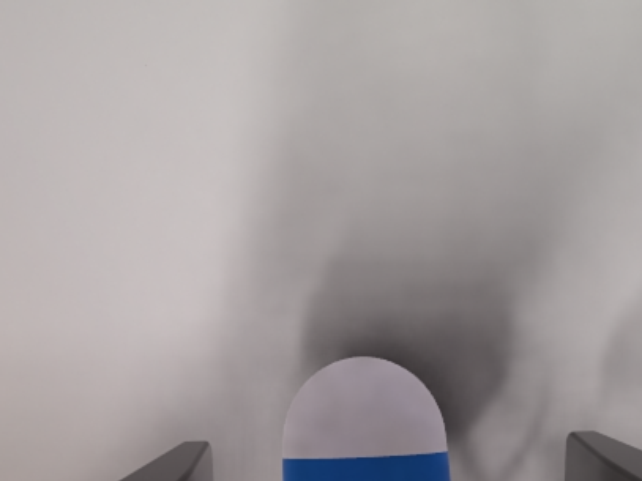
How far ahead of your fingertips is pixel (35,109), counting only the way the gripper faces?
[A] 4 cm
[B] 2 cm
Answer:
A
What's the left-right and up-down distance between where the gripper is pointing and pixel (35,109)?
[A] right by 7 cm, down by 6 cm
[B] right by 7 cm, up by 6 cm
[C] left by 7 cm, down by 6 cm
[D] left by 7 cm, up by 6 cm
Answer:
D
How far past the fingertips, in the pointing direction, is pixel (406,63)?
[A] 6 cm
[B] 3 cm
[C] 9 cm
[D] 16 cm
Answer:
B
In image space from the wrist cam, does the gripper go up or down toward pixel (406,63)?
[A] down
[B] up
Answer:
B
